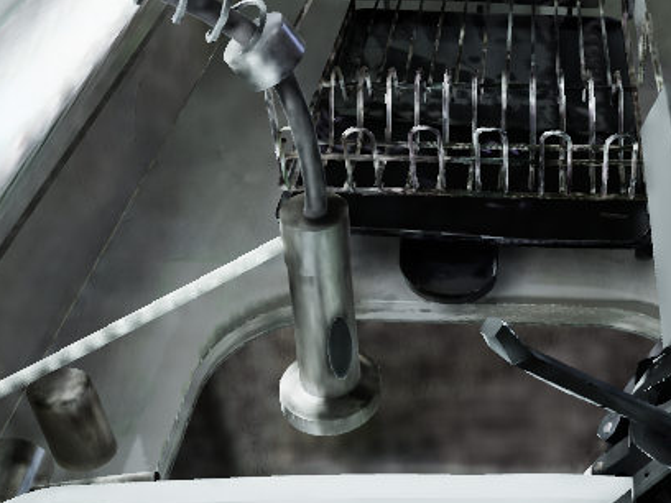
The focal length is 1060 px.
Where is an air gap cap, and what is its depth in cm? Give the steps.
Location: (76, 419)
Endpoints: (43, 433), (103, 407)
Span in the image = sqrt((103 - 43)^2 + (433 - 407)^2) = 65 px
Real span ≈ 4.2 cm
Distance from the camera = focal length * real span / span in the image = 1060 * 4.2 / 65 = 68.5 cm
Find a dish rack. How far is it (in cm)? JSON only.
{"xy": [438, 110], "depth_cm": 103.0}
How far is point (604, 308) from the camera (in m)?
0.87
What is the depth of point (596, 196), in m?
0.84
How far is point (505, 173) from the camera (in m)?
0.83
